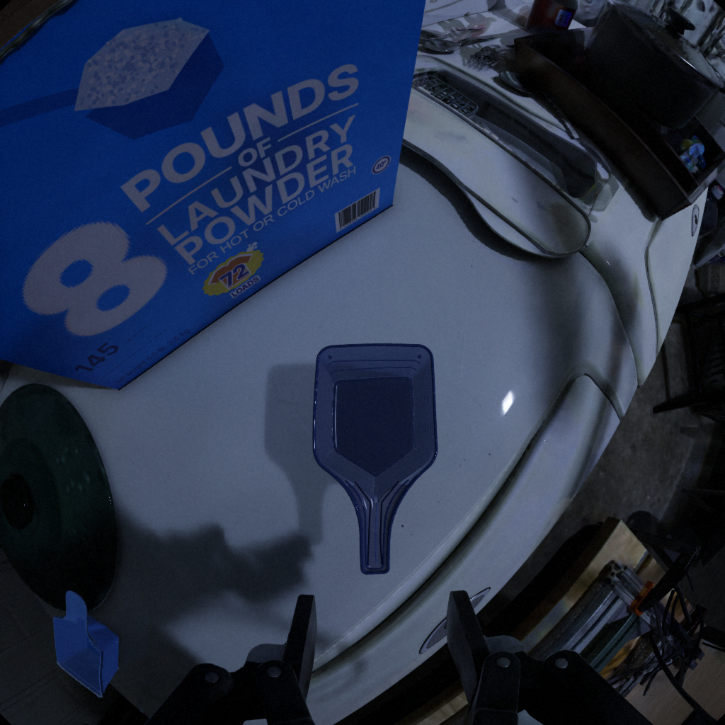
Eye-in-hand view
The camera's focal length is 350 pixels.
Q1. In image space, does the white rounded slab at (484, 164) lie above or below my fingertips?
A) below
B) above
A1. B

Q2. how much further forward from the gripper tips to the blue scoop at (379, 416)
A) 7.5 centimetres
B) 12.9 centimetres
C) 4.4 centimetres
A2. B

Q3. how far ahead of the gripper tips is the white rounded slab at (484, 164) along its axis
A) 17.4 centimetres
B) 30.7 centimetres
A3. A

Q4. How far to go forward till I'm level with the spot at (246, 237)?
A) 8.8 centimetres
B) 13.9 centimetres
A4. A

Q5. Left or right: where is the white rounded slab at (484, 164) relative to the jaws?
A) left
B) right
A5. B

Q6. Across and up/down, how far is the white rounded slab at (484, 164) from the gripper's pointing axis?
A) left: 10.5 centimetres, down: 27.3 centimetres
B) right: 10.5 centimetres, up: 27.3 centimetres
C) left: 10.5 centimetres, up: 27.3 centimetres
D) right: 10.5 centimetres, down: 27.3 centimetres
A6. B

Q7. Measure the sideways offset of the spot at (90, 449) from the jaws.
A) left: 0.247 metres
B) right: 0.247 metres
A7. A

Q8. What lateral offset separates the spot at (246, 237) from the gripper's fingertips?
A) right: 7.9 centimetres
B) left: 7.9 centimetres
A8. B

